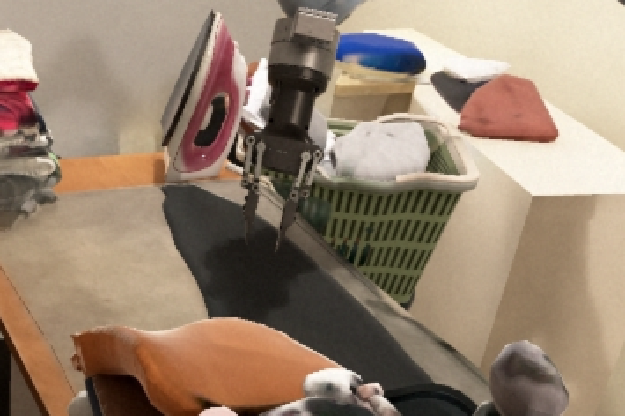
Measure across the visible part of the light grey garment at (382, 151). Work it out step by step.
Actual span ~ 16.1 cm
Endpoints: (330, 149), (429, 153)
Apparent span = sqrt((429 - 330)**2 + (153 - 149)**2) = 99 px
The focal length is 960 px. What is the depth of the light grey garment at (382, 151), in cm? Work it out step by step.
Distance from the camera = focal length * actual span / apparent span = 960 * 16.1 / 99 = 156.1 cm
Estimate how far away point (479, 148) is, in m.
1.805
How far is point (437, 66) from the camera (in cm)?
226.1
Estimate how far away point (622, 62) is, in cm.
202.8
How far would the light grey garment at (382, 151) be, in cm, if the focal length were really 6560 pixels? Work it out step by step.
Distance from the camera = focal length * actual span / apparent span = 6560 * 16.1 / 99 = 1066.8 cm
